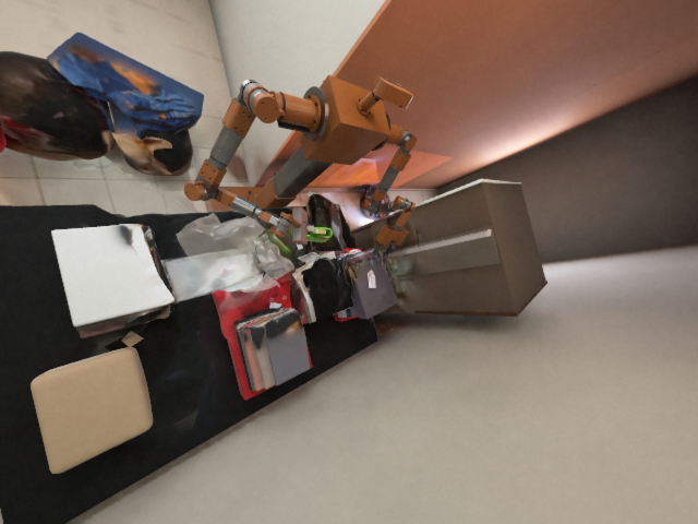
Query: Taking depth into account, what's the distance between the beige rounded block at x=110, y=402 and the spot at x=389, y=209? A rough figure will do. Write numbers in words.
Result: one hundred thirty-two centimetres
Query: At what distance from the camera does the beige rounded block at x=110, y=402 appear? A rough figure will do. Write numbers in words.
Result: seventy-eight centimetres
Query: does the camera sit more than 91 centimetres from the spot at x=307, y=183
Result: yes
Query: How far back from the black folded garment at x=317, y=280 is the spot at x=490, y=84 along the optical axis? A rough figure will do. Write numbers in words.
Result: thirty-two centimetres
Query: If I'm looking through this camera, how far away is the blue cloth at x=161, y=103? A rough figure will do. Write numbers in words.
Result: one hundred forty-six centimetres
Query: Can you tell me whether the spot at x=365, y=56 or the spot at x=382, y=270 is closer to the camera?
Result: the spot at x=365, y=56
Query: If you measured from the camera, how much farther would the spot at x=389, y=209 be than the spot at x=230, y=307? A rough figure will do. Write numbers in words.
Result: seventeen centimetres
